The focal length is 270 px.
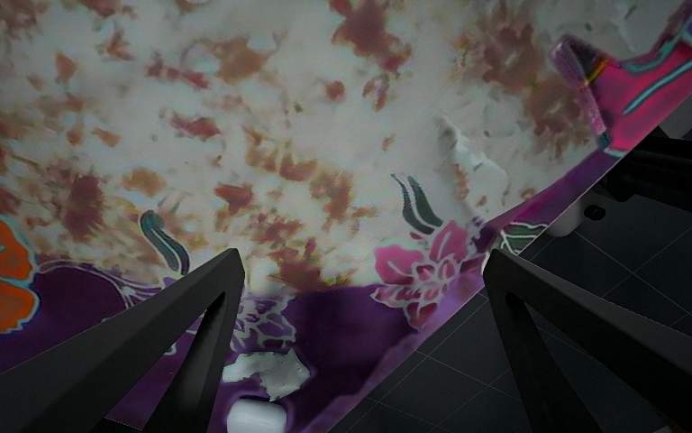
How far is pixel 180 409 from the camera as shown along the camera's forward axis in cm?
7.1

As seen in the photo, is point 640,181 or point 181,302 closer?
point 181,302

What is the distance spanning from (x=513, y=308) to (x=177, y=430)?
101 millimetres

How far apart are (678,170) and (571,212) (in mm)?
267

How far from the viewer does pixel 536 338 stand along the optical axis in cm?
8.1

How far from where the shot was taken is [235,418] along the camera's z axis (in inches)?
9.16

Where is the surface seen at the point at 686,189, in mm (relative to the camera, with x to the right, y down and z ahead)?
(632, -49, 499)

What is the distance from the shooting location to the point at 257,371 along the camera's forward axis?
226 millimetres

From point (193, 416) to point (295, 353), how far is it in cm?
17.4

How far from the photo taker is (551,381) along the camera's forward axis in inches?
2.94

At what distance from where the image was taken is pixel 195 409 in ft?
0.234

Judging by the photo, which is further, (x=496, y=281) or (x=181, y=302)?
(x=496, y=281)

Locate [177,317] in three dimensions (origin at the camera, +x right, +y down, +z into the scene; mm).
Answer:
(-39, 23, 62)

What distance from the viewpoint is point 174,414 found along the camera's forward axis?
0.071m

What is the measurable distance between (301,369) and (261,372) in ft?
0.113

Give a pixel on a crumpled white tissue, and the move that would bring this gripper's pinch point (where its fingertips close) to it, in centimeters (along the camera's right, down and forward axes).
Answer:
[289, 371], offset (-5.4, 11.3, 12.6)

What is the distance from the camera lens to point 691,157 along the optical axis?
0.519 m

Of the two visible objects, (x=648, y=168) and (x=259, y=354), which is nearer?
(x=259, y=354)
